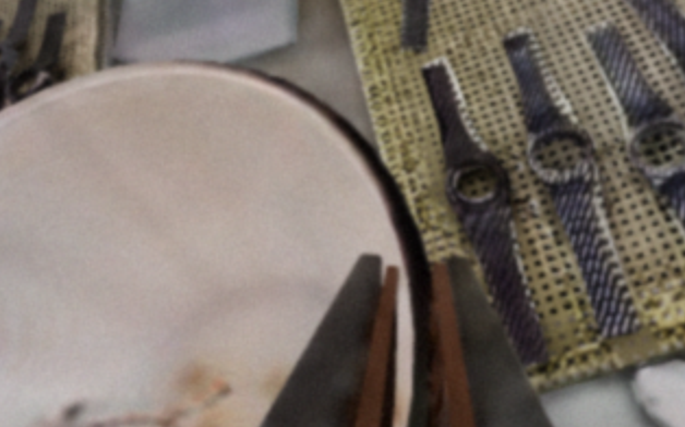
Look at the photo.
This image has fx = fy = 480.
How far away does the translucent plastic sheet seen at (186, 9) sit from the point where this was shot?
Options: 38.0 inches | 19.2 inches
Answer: 19.2 inches
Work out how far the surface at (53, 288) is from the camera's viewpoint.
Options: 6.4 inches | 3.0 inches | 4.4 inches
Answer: 6.4 inches
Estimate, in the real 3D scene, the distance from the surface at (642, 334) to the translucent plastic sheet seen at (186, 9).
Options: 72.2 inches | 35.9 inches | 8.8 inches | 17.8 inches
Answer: 17.8 inches
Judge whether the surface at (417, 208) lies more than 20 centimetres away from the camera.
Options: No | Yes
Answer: Yes
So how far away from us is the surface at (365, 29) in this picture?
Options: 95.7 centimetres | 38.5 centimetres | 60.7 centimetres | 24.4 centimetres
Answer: 38.5 centimetres
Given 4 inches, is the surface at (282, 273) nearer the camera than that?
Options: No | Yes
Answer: No
